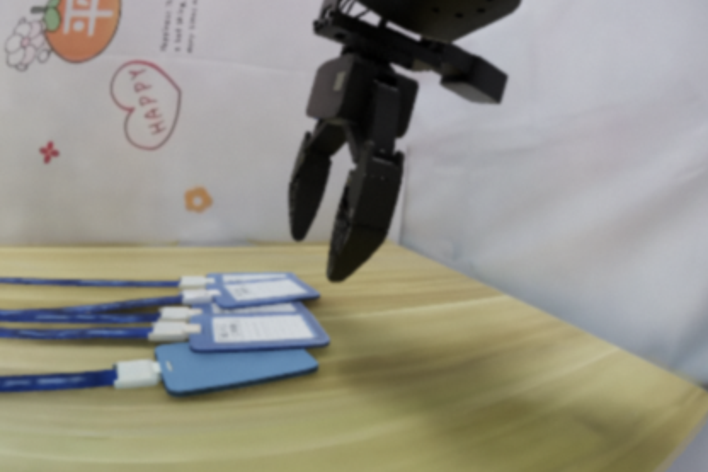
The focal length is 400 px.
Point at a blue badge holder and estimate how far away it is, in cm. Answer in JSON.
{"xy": [285, 334], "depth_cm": 31.0}
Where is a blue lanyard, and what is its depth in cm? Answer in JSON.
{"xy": [24, 382], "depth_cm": 20.4}
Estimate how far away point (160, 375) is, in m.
0.242
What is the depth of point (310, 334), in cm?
31.2
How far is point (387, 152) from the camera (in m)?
0.244
